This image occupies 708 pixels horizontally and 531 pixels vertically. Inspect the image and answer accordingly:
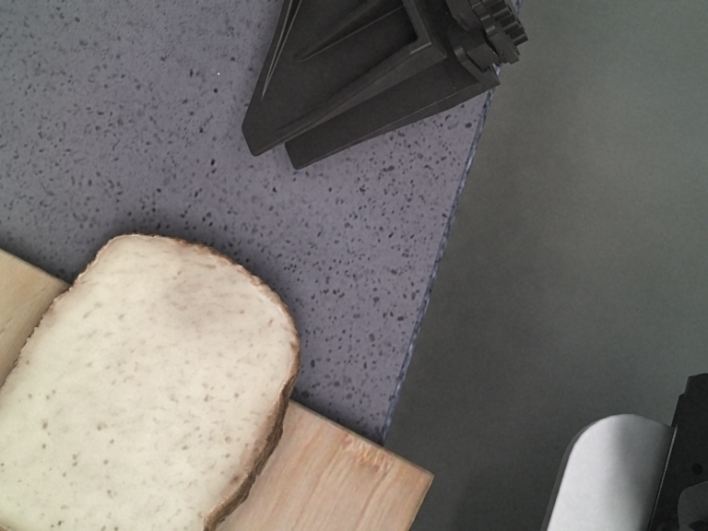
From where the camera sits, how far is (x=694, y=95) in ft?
4.854

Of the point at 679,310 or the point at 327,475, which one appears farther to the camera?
the point at 679,310

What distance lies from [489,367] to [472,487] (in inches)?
5.71

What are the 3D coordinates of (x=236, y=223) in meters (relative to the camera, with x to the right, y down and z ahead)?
(-0.052, -0.019, 0.496)

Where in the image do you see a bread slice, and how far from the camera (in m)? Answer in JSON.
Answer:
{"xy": [197, 349], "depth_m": 0.446}

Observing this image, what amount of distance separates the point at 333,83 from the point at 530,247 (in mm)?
1045

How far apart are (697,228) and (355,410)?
1.053m

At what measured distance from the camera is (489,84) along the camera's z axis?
432 millimetres

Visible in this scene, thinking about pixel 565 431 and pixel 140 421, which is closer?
pixel 140 421

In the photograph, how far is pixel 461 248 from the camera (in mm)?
1398

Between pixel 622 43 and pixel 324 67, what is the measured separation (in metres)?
1.182

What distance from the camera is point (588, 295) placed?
1.397 metres

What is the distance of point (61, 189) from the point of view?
1.618ft

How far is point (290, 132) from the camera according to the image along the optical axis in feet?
1.286

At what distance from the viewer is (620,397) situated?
4.484ft

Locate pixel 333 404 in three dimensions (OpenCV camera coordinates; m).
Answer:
(-0.009, 0.059, 0.479)

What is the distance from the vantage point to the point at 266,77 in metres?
0.395

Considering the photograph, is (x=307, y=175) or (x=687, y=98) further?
(x=687, y=98)
